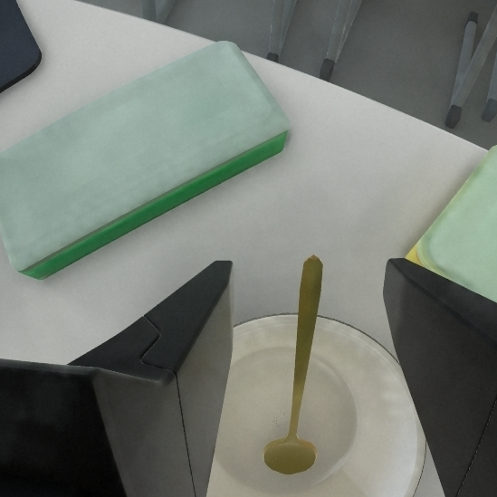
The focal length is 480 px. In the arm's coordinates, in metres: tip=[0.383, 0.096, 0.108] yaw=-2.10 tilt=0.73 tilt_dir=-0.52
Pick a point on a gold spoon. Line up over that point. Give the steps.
Gold spoon: at (282, 453)
Going straight down, the gripper lands at: (306, 291)
Offset right in the picture ≈ -0.003 m
Offset up in the picture ≈ -0.056 m
Picture right, in the arm's axes = (cos(yaw), sin(yaw)) = (cos(-2.10), sin(-2.10)) = (-0.505, -0.863)
Picture up, in the arm's axes = (-sin(yaw), cos(yaw)) = (0.863, -0.505)
Move = offset right × picture right + offset up × picture up = -0.003 × (-0.505, -0.863) + (-0.056) × (0.863, -0.505) = (-0.047, 0.031) m
New position = tip + move = (0.383, 0.096) + (-0.047, 0.031) = (0.336, 0.127) m
Length of the move = √((-0.047)² + 0.031²) = 0.056 m
Lined up before moving (within 0.02 m)? 0.056 ≥ 0.02, so no
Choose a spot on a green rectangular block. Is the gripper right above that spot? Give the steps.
Green rectangular block: at (34, 186)
Going straight down, the gripper lands at: (306, 291)
Offset right in the picture ≈ -0.125 m
Offset up in the picture ≈ 0.068 m
Picture right, in the arm's axes = (cos(yaw), sin(yaw)) = (cos(-2.10), sin(-2.10)) = (-0.505, -0.863)
Picture up, in the arm's axes = (-sin(yaw), cos(yaw)) = (0.863, -0.505)
Move = offset right × picture right + offset up × picture up = -0.125 × (-0.505, -0.863) + 0.068 × (0.863, -0.505) = (0.122, 0.074) m
New position = tip + move = (0.383, 0.096) + (0.122, 0.074) = (0.505, 0.170) m
Length of the move = √(0.122² + 0.074²) = 0.143 m
Lined up (within 0.02 m)? 0.143 ≥ 0.02, so no
